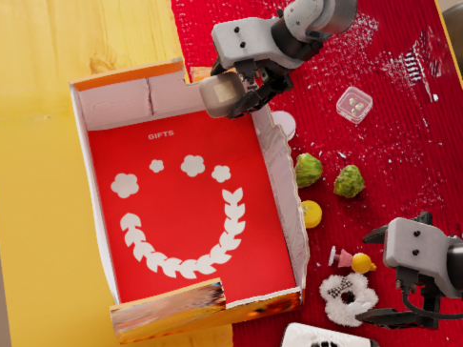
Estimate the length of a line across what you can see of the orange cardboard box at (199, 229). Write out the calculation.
True size ≈ 31.5 cm
Opposite edges: (168, 60), (218, 325)
Size in the image = √((218 - 168)² + (325 - 60)²) = 270 px
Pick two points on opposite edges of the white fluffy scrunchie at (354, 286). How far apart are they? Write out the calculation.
True size ≈ 5.6 cm
Opposite edges: (325, 312), (366, 287)
Size in the image = √((366 - 325)² + (312 - 287)²) = 48 px
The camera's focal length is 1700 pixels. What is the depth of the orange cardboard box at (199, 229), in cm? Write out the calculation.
Depth = focal length × true size / size in the image = 1700 × 31.5 / 270 = 198.3 cm
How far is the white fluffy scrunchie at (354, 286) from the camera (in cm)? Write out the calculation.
Depth = focal length × true size / size in the image = 1700 × 5.6 / 48 = 198.3 cm
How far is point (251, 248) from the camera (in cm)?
199.6
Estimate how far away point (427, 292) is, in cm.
174.0
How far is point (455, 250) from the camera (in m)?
1.719
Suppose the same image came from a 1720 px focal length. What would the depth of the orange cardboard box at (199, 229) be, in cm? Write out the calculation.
Depth = focal length × true size / size in the image = 1720 × 31.5 / 270 = 200.7 cm
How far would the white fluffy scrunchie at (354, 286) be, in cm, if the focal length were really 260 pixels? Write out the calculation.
Depth = focal length × true size / size in the image = 260 × 5.6 / 48 = 30.3 cm
